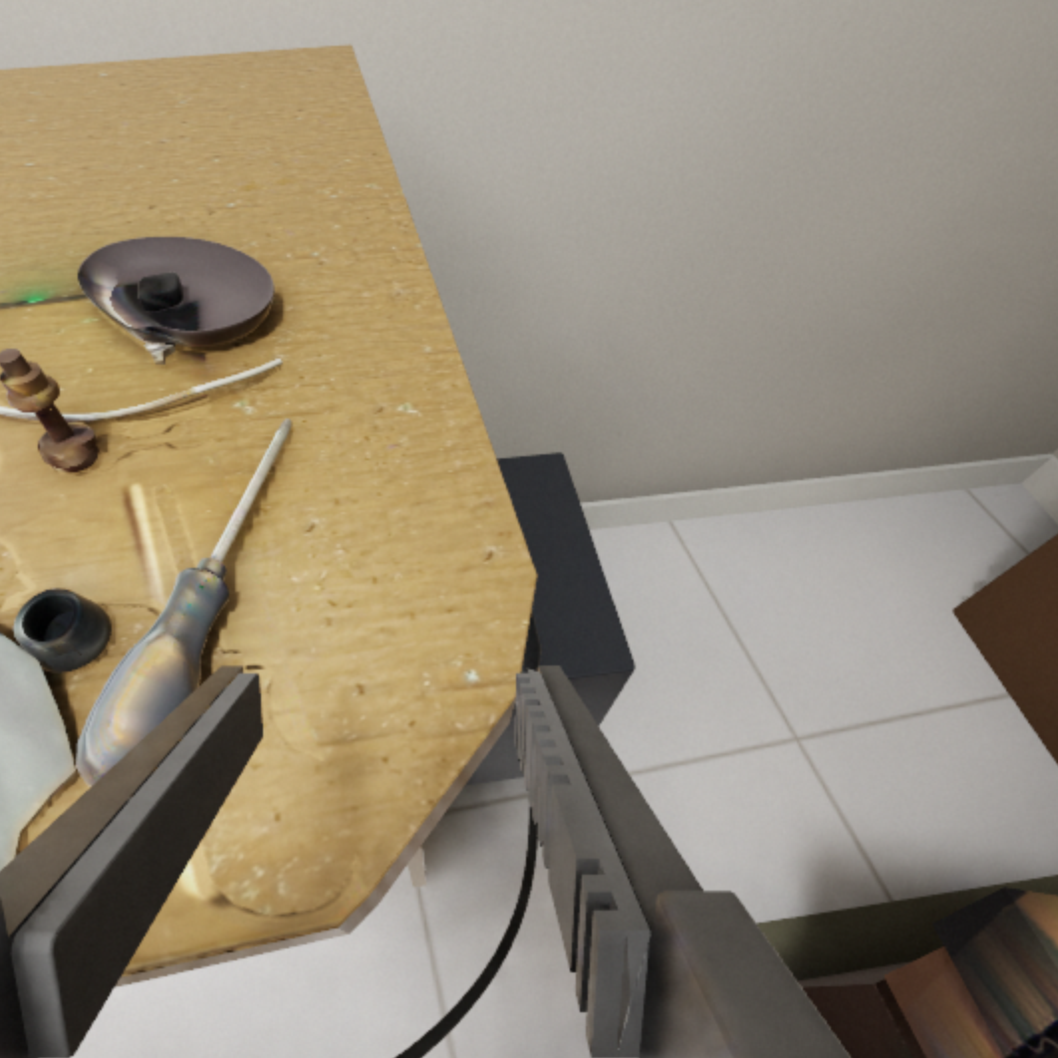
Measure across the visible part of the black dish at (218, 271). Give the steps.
True span ≈ 8.6 cm
Edge pixels: (84, 291), (274, 291)
Span in the image = 274 − 84 = 190 px
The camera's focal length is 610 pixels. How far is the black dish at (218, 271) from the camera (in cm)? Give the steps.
Distance from the camera = focal length × true span ÷ span in the image = 610 × 8.6 ÷ 190 = 27.6 cm
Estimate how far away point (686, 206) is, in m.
0.672
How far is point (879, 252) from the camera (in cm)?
75.1
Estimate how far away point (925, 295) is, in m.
0.815
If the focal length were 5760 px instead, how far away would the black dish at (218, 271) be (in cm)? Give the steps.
Distance from the camera = focal length × true span ÷ span in the image = 5760 × 8.6 ÷ 190 = 260.7 cm
